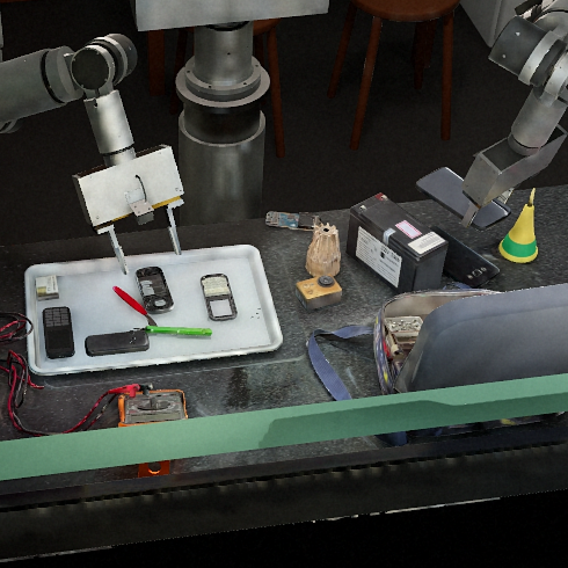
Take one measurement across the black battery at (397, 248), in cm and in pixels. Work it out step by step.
Real size ≈ 17.4 cm
Opposite edges: (350, 214), (440, 280)
Size in the image = √((440 - 350)² + (280 - 214)²) = 112 px
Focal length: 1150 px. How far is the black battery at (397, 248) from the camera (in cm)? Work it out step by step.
Distance = focal length × real size / size in the image = 1150 × 17.4 / 112 = 178.7 cm
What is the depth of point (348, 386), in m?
1.680
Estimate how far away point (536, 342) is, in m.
1.457
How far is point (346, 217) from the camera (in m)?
1.954
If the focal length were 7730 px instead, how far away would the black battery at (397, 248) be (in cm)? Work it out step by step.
Distance = focal length × real size / size in the image = 7730 × 17.4 / 112 = 1200.9 cm
